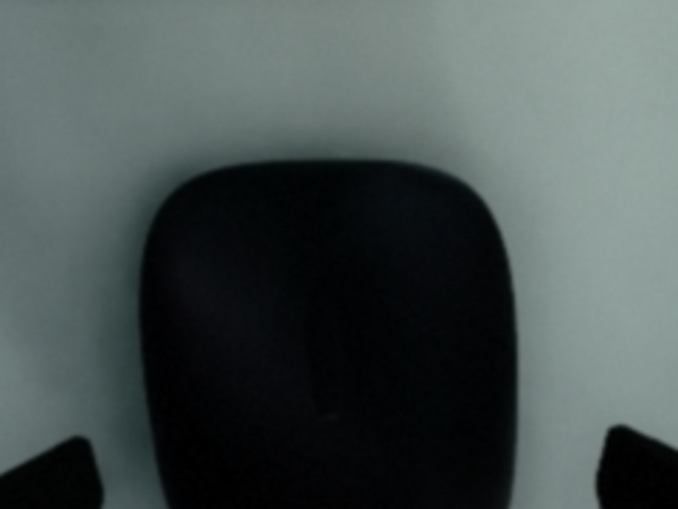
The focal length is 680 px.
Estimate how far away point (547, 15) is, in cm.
11.3
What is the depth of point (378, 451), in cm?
10.1
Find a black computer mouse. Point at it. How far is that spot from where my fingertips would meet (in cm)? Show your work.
Where the fingertips would meet: at (350, 470), depth ≈ 10.9 cm
Black computer mouse: at (316, 336), depth ≈ 9.5 cm
Forward = object depth − fingertip depth = 9.5 − 10.9 = -1.4 cm
Right of the fingertips ≈ -0.5 cm
Down from the fingertips ≈ -2.6 cm
Straight-line distance = √(forward² + right² + down²) = √((-1.4)² + (-0.5)² + (-2.6)²) = 3.0 cm
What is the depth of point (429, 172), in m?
0.106
